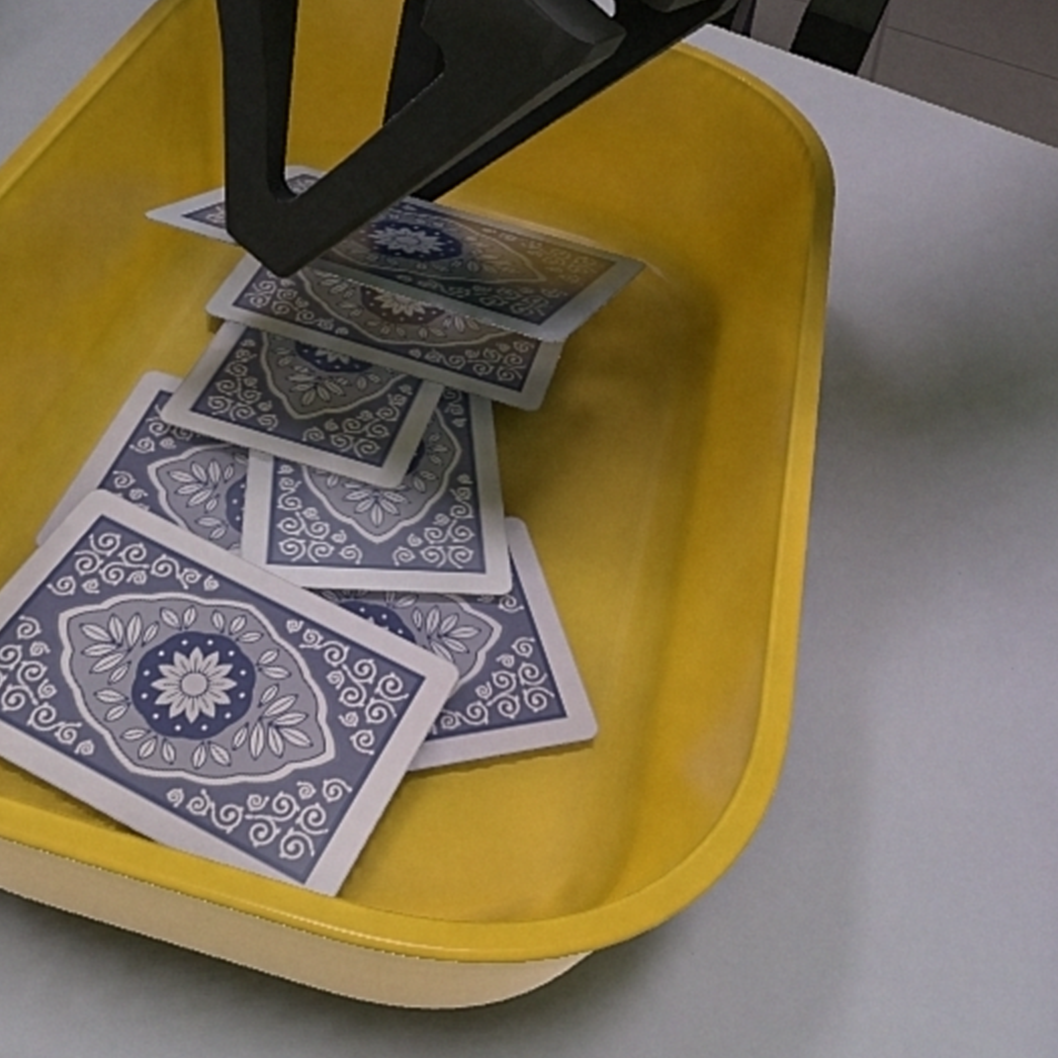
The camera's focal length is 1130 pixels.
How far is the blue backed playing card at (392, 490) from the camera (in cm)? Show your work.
Real span ≈ 5.8 cm
Endpoints: (244, 490), (501, 490)
Apparent span = 501 − 244 = 257 px
Depth = focal length × real span ÷ apparent span = 1130 × 5.8 ÷ 257 = 25.5 cm
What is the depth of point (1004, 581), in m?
0.276
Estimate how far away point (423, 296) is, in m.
0.202
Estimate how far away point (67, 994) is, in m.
0.188
